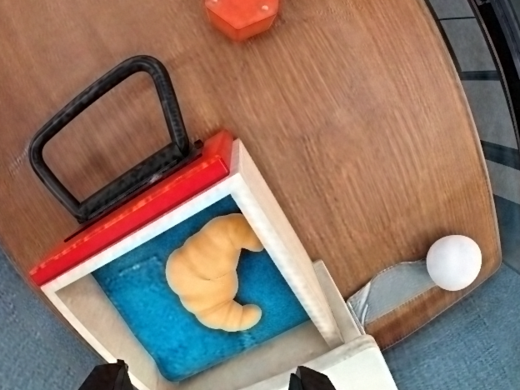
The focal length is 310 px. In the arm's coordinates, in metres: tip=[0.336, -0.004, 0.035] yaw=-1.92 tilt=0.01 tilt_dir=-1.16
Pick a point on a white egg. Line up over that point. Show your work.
White egg: pixel (462, 254)
Going straight down, the gripper lands at: (217, 286)
Gap right in the image: about 0.180 m
Gap up in the image: about -0.014 m (as if seen from straight overhead; perspective puts the point's pixel above the landing spot)
Image right, in the arm's axes = (cos(yaw), sin(yaw)) = (cos(-1.92), sin(-1.92)) = (-0.342, -0.940)
Image up, in the arm's axes = (-sin(yaw), cos(yaw)) = (0.940, -0.342)
Move = gap right * image right + gap up * image up = 0.180 * (-0.342, -0.940) + (-0.014) * (0.940, -0.342) = (-0.075, -0.164) m
New position = tip + move = (0.336, -0.004) + (-0.075, -0.164) = (0.261, -0.168) m
Distance to move = sqrt((-0.075)^2 + (-0.164)^2) = 0.180 m
Lined up already (within 0.02 m)? 0.180 >= 0.02, so no
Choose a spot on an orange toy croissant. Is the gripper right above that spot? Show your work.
Orange toy croissant: pixel (197, 268)
Going straight down, the gripper lands at: (217, 286)
Gap right in the image: about -0.009 m
Gap up in the image: about 0.011 m
Image right, in the arm's axes = (cos(yaw), sin(yaw)) = (cos(-1.92), sin(-1.92)) = (-0.342, -0.940)
Image up, in the arm's axes = (-sin(yaw), cos(yaw)) = (0.940, -0.342)
Move = gap right * image right + gap up * image up = -0.009 * (-0.342, -0.940) + 0.011 * (0.940, -0.342) = (0.013, 0.005) m
New position = tip + move = (0.336, -0.004) + (0.013, 0.005) = (0.349, 0.001) m
Distance to move = sqrt(0.013^2 + 0.005^2) = 0.014 m
Lined up (within 0.02 m)? 0.014 < 0.02, so yes
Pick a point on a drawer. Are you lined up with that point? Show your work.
Drawer: pixel (169, 202)
Going straight down, the gripper lands at: (217, 286)
Gap right in the image: about -0.017 m
Gap up in the image: about 0.050 m
Image right, in the arm's axes = (cos(yaw), sin(yaw)) = (cos(-1.92), sin(-1.92)) = (-0.342, -0.940)
Image up, in the arm's axes = (-sin(yaw), cos(yaw)) = (0.940, -0.342)
Move = gap right * image right + gap up * image up = -0.017 * (-0.342, -0.940) + 0.050 * (0.940, -0.342) = (0.053, -0.001) m
New position = tip + move = (0.336, -0.004) + (0.053, -0.001) = (0.389, -0.005) m
Distance to move = sqrt(0.053^2 + (-0.001)^2) = 0.053 m
Lined up (within 0.02 m)? 0.053 >= 0.02, so no
